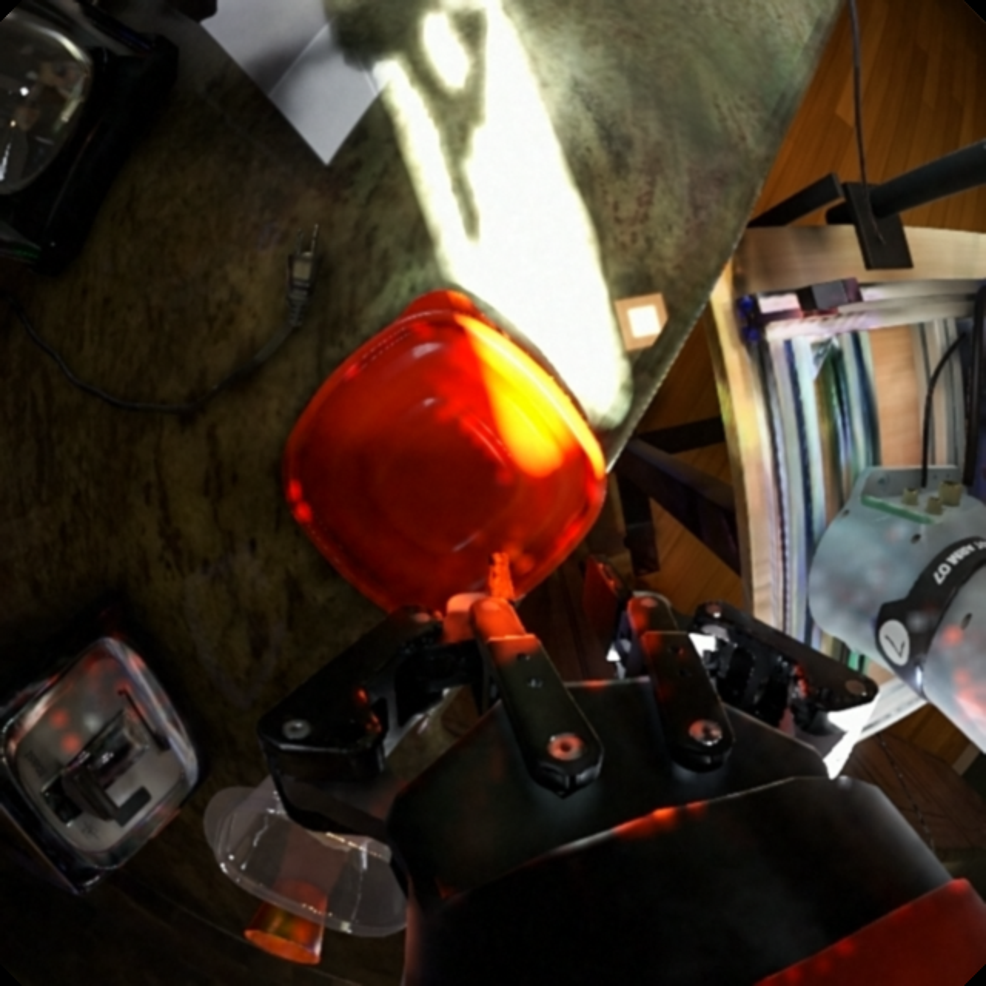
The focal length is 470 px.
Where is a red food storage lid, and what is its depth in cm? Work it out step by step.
Position in the image: (370, 449)
Edge pixels: (338, 368), (546, 576)
Size in pixels = sqrt((546 - 338)^2 + (576 - 368)^2) = 294 px
True size: about 15.7 cm
Distance from the camera = focal length * true size / size in pixels = 470 * 15.7 / 294 = 25.1 cm
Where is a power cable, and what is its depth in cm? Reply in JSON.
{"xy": [301, 271], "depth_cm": 21.0}
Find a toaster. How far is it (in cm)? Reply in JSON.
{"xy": [91, 768], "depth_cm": 17.9}
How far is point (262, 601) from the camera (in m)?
0.27
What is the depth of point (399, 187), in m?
0.22
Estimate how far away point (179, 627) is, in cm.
28.1
